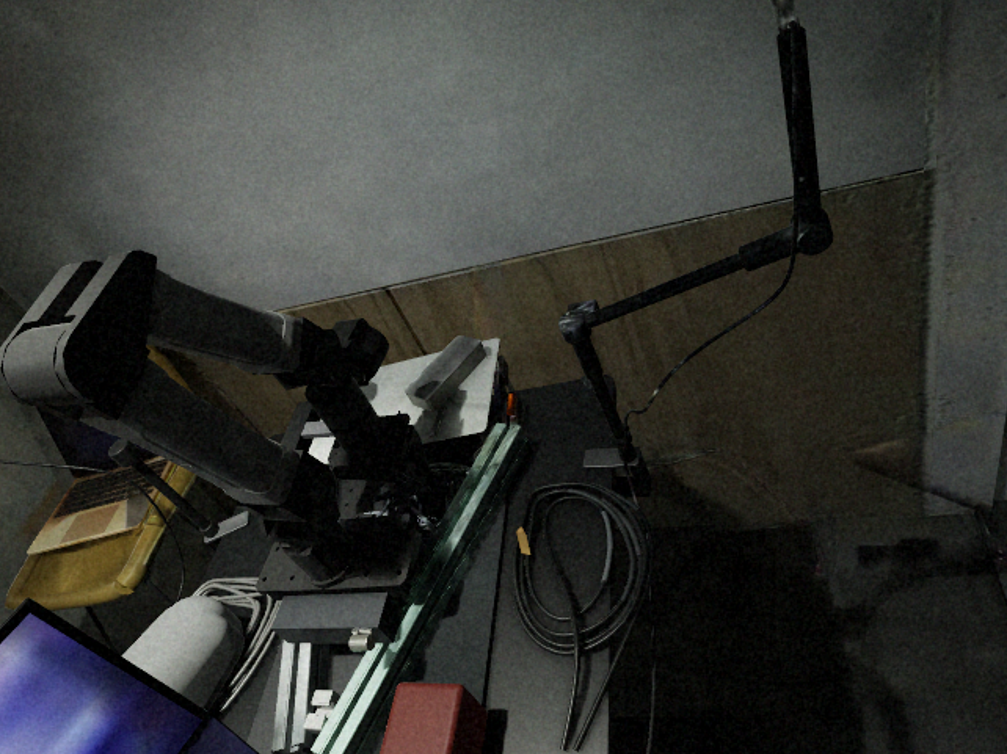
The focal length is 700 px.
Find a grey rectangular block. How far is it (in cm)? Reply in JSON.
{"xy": [433, 386], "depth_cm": 96.6}
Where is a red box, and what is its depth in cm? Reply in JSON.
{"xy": [436, 717], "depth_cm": 63.2}
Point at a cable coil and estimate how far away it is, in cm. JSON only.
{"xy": [523, 543], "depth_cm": 80.8}
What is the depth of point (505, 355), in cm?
145.8
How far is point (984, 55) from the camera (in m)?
0.90
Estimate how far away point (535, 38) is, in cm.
98.8
